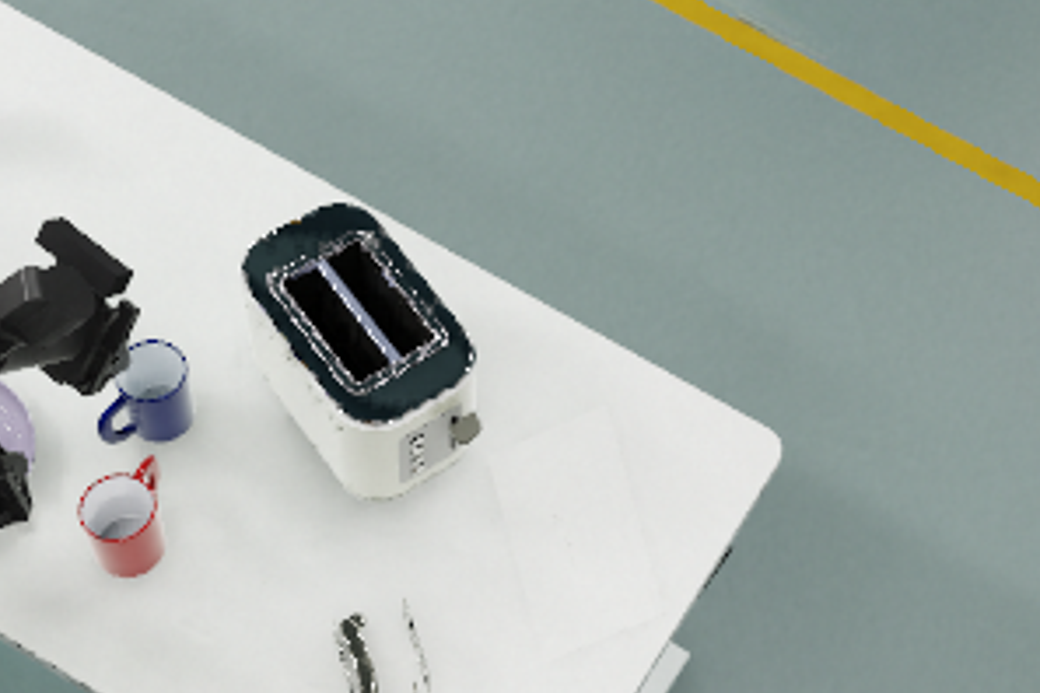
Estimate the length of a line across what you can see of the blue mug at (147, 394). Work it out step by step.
Actual span ≈ 10.3 cm
Endpoints: (147, 340), (147, 440)
Apparent span = 440 - 340 = 100 px
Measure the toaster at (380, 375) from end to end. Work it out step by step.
Actual span ≈ 29.7 cm
Endpoints: (274, 231), (449, 468)
Apparent span = √((449 - 274)² + (468 - 231)²) = 295 px
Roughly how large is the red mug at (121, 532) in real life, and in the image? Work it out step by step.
Actual span ≈ 10.4 cm
Endpoints: (117, 472), (124, 577)
Apparent span = √((124 - 117)² + (577 - 472)²) = 105 px
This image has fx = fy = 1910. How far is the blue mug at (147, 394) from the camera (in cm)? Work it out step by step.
Depth = focal length · actual span / apparent span = 1910 · 10.3 / 100 = 196.7 cm
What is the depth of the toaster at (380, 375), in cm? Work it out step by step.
Depth = focal length · actual span / apparent span = 1910 · 29.7 / 295 = 192.3 cm
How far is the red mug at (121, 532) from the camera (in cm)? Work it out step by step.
Depth = focal length · actual span / apparent span = 1910 · 10.4 / 105 = 189.2 cm
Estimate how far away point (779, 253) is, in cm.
316.4
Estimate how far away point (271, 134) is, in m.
3.142
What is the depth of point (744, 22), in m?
3.417
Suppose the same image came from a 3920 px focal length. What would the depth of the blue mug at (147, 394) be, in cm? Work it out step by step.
Depth = focal length · actual span / apparent span = 3920 · 10.3 / 100 = 403.8 cm
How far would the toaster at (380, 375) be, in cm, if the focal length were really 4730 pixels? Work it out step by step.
Depth = focal length · actual span / apparent span = 4730 · 29.7 / 295 = 476.2 cm
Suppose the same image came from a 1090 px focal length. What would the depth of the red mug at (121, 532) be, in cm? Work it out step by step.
Depth = focal length · actual span / apparent span = 1090 · 10.4 / 105 = 108.0 cm
